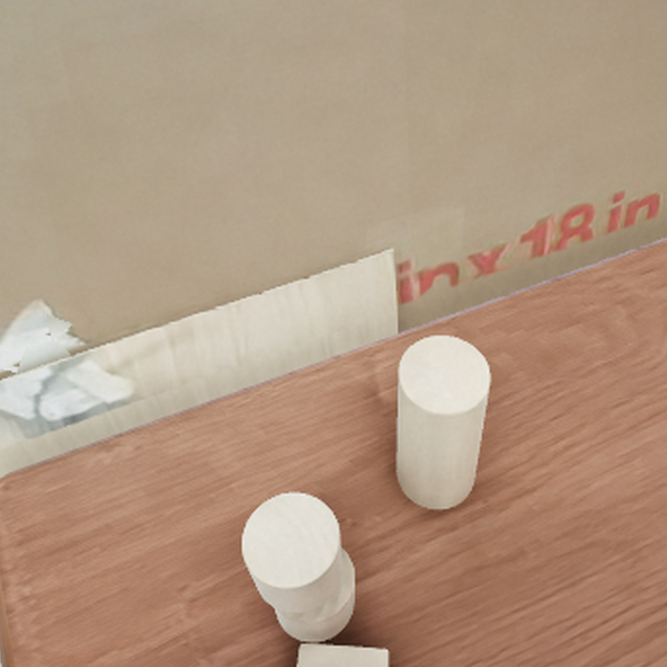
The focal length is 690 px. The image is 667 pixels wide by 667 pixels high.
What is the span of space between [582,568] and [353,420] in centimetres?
10.7

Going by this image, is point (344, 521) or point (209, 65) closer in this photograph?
point (209, 65)

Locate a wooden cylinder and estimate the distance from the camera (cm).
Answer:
[279,550], 19.8 cm

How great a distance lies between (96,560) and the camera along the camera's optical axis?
0.259 metres

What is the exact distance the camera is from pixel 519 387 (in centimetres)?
29.7

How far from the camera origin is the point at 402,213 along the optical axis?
0.988 feet

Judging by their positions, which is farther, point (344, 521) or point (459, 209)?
point (459, 209)

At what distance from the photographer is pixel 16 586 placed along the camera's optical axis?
25.5 cm

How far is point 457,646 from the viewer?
0.237 metres

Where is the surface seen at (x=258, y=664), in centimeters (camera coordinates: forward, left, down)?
(23.6, 2.6, 11.5)

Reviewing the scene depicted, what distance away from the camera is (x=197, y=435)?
0.945 feet

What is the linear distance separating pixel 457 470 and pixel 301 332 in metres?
0.103

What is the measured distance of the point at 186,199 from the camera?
26.1cm

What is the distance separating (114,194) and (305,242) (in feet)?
0.255

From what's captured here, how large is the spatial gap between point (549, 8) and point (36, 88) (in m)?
0.187

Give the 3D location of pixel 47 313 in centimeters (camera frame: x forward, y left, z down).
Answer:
(26.9, 10.7, -0.7)

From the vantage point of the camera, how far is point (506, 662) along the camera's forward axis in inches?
9.19

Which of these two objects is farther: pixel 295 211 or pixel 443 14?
pixel 295 211
